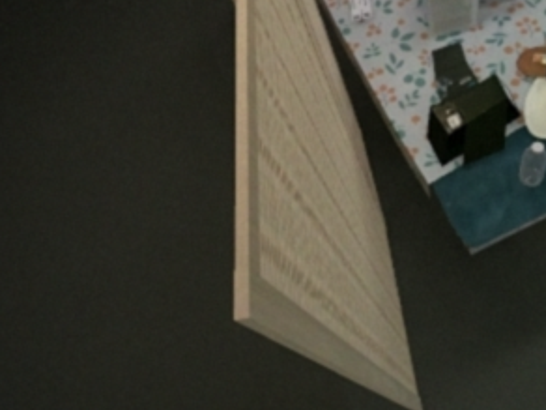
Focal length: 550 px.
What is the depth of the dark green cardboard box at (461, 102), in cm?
157.0
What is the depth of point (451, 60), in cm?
176.1
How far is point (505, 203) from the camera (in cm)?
151.8
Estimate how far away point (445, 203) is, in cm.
155.1
